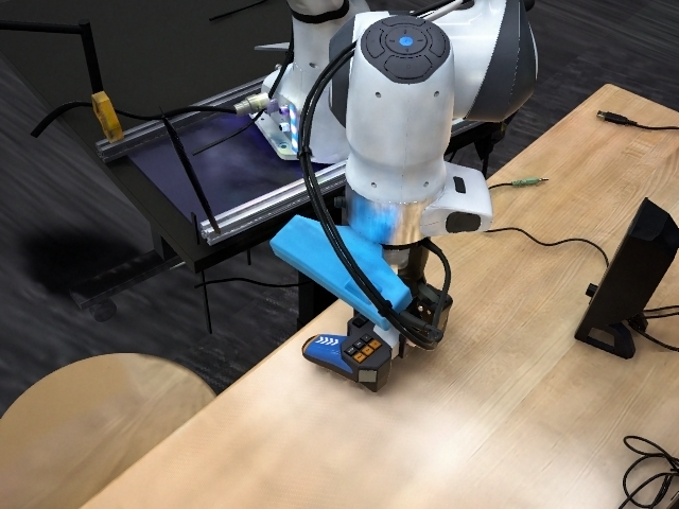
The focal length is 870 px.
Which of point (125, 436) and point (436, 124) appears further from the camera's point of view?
point (125, 436)

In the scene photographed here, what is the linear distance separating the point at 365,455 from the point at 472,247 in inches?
12.82

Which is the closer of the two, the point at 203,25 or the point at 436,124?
the point at 436,124

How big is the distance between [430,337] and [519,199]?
19.69 inches

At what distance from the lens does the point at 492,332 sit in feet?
3.129

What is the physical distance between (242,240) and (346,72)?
1.756ft

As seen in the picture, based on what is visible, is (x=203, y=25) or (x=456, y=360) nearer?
(x=456, y=360)

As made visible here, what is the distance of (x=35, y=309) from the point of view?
2256mm

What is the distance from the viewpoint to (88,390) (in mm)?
1264

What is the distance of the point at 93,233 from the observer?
2465mm

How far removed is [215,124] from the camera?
1399 mm

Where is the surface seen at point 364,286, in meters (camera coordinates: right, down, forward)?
(0.018, 0.023, 0.613)

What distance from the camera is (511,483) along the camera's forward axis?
0.818 metres

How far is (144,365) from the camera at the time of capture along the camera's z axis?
1.299 meters

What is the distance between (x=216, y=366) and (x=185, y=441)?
1301mm

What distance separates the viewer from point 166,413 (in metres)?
1.239

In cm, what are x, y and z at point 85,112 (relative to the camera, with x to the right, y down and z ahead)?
(-41.9, -23.4, 143.1)
